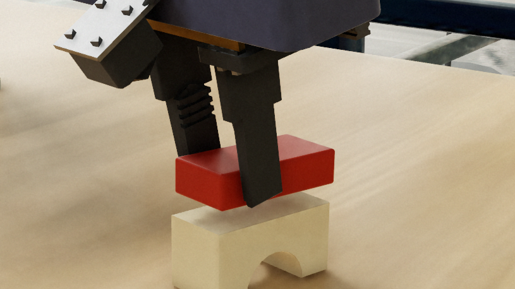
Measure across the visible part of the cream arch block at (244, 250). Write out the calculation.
Real size ≈ 6.6 cm
Edge pixels: (171, 262), (328, 238)
Size in the image = √((328 - 171)² + (262 - 238)²) = 159 px
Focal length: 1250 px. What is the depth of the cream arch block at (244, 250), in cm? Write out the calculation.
Distance from the camera = focal length × real size / size in the image = 1250 × 6.6 / 159 = 51.9 cm
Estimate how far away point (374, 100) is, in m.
0.802
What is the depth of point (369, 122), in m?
0.751
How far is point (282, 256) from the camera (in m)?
0.522
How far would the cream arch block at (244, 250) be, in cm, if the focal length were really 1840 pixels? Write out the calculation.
Distance from the camera = focal length × real size / size in the image = 1840 × 6.6 / 159 = 76.4 cm
